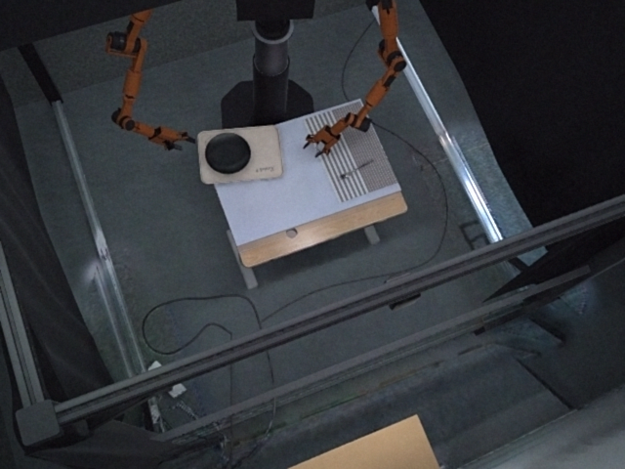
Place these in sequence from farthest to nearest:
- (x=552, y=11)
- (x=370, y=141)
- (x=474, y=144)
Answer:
(x=474, y=144)
(x=370, y=141)
(x=552, y=11)

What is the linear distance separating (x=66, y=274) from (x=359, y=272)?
4.972 feet

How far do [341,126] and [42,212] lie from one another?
5.796 feet

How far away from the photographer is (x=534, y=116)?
3.25 metres

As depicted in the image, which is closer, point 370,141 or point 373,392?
point 370,141

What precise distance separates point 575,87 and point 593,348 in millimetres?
1510

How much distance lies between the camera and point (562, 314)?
373.1 centimetres

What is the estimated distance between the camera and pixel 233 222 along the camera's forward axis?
3108mm

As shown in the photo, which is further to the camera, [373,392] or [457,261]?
[373,392]

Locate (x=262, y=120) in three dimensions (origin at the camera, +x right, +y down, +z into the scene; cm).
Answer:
(-23.8, -53.9, 332.2)

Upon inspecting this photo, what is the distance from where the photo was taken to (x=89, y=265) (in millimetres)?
3621

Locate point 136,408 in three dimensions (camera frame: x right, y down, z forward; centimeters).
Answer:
(-85.9, 84.9, 341.8)

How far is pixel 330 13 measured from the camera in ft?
13.81

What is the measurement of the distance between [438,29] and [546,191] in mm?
1190

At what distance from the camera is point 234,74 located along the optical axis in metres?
4.03

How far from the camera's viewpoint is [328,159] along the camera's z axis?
3234 mm

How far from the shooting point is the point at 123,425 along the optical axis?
2.15m
